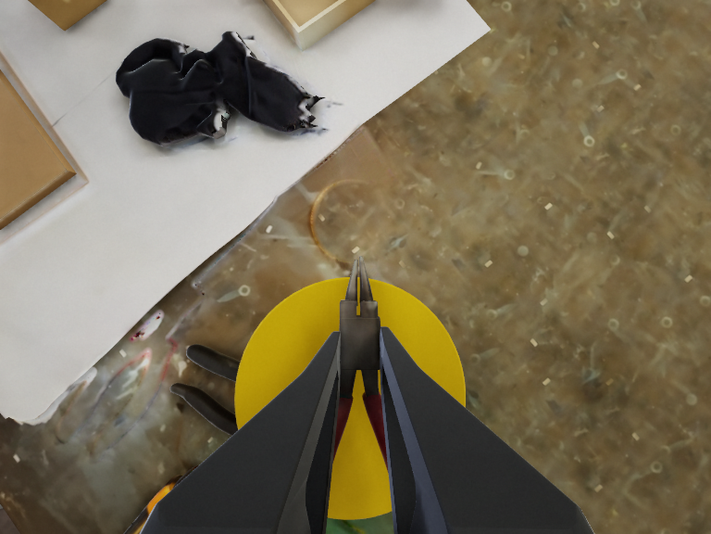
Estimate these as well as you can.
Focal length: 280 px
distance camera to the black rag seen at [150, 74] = 26.2 cm
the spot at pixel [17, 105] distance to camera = 26.8 cm
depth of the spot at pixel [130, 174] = 27.5 cm
